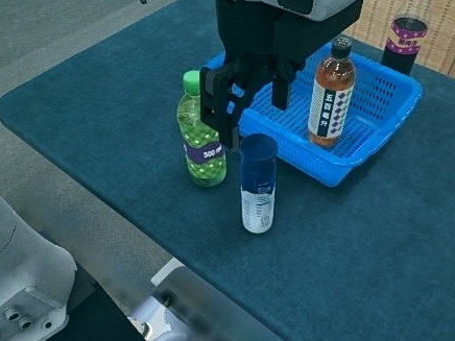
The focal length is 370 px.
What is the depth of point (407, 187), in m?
0.652
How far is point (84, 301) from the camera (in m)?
0.519
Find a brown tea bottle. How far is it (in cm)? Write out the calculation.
Pixel: (328, 93)
Endpoints: (312, 96), (348, 103)
Size in the image = √((348 − 312)² + (103 − 96)²) = 37 px
Physical size ≈ 6.2 cm
Depth = focal length × physical size ÷ size in the image = 370 × 6.2 ÷ 37 = 62.0 cm
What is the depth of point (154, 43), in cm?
90.2
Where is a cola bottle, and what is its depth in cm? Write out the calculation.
Pixel: (398, 45)
Endpoints: (392, 21), (425, 34)
Size in the image = √((425 − 392)² + (34 − 21)²) = 35 px
Physical size ≈ 6.3 cm
Depth = focal length × physical size ÷ size in the image = 370 × 6.3 ÷ 35 = 66.6 cm
